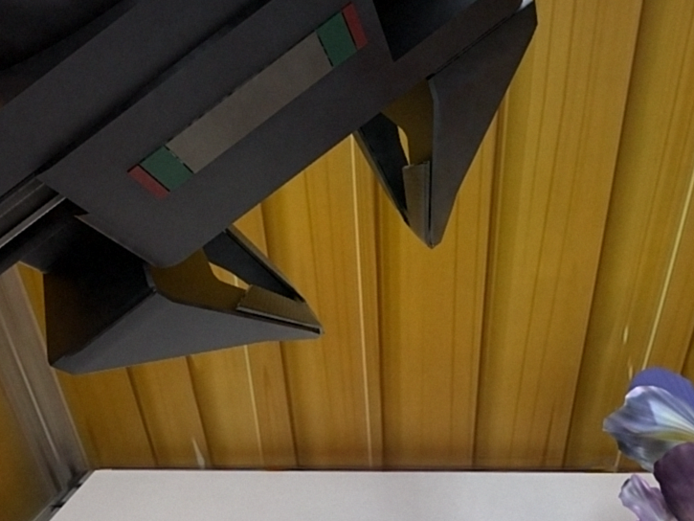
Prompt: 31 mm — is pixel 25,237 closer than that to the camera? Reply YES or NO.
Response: NO.

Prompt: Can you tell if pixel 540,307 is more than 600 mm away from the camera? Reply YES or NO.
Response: NO.

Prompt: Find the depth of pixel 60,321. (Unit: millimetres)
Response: 69

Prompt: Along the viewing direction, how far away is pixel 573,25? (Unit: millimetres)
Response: 356

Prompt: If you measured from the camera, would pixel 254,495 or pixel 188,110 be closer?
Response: pixel 188,110

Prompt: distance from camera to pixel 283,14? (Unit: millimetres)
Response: 49

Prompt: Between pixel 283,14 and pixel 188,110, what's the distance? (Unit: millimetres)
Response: 15

